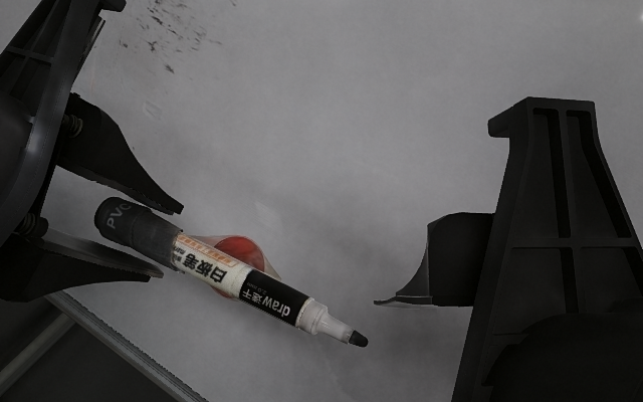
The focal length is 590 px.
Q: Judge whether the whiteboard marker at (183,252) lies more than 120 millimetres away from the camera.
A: Yes
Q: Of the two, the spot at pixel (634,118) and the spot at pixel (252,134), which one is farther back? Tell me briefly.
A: The spot at pixel (252,134), it's more distant.
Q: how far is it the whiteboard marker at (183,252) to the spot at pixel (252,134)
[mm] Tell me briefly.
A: ~115 millimetres
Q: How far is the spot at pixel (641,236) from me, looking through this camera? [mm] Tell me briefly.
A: That's 270 millimetres.
